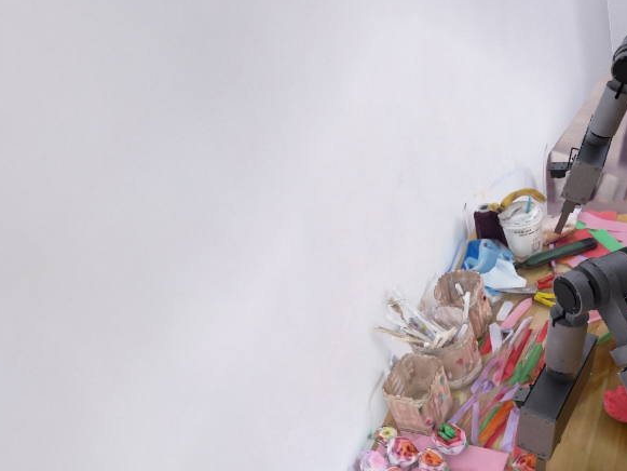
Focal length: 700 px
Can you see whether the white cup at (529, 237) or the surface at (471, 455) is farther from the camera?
The white cup at (529, 237)
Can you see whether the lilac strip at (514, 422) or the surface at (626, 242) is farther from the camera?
The surface at (626, 242)
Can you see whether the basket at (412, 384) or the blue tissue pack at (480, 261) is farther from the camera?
The blue tissue pack
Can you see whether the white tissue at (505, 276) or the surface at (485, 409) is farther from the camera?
The white tissue at (505, 276)
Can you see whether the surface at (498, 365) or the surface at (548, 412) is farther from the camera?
The surface at (498, 365)
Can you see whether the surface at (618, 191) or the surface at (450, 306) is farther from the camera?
The surface at (618, 191)
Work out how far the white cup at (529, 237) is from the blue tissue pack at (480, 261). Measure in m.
Roughly 0.11 meters
